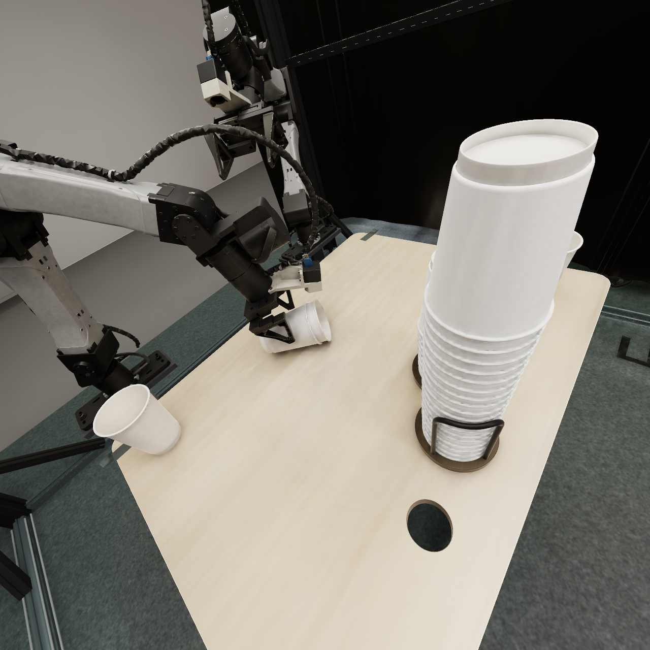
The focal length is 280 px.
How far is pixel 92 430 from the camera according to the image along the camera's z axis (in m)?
0.570

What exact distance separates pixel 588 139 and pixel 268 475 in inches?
18.74

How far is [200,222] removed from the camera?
14.85 inches

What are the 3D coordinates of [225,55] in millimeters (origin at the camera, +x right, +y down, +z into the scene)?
(-159, -431, 454)

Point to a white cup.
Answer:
(320, 329)

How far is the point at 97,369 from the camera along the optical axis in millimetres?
537

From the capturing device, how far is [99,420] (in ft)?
1.451

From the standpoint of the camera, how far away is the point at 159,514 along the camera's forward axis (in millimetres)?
424

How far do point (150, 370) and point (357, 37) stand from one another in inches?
58.20

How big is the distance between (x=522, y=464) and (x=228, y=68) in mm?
737

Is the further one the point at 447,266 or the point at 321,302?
the point at 321,302

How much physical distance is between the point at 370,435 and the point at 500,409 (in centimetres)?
20.5

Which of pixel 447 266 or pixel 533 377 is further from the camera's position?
pixel 533 377

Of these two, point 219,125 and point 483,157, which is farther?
point 219,125

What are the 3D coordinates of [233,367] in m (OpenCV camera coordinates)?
(-0.192, 0.090, 0.598)

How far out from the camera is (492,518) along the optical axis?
1.076ft

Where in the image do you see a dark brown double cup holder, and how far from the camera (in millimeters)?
[465,467], 359 millimeters

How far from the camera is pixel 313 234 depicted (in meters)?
0.448

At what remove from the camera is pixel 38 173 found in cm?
32.9
